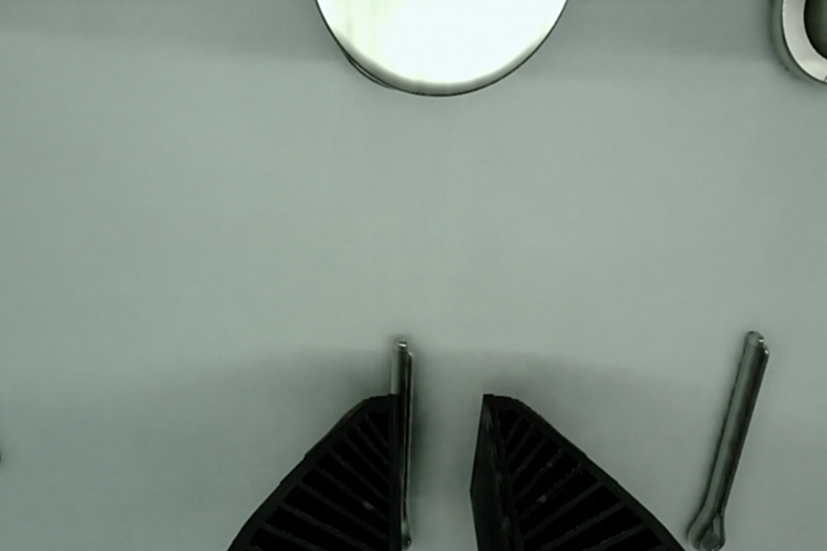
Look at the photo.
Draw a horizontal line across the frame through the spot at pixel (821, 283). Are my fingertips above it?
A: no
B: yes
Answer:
A
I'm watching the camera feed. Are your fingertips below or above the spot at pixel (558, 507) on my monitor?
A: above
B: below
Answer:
A
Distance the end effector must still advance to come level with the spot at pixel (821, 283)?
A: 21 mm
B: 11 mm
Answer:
A
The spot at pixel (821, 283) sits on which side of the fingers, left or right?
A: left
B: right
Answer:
B
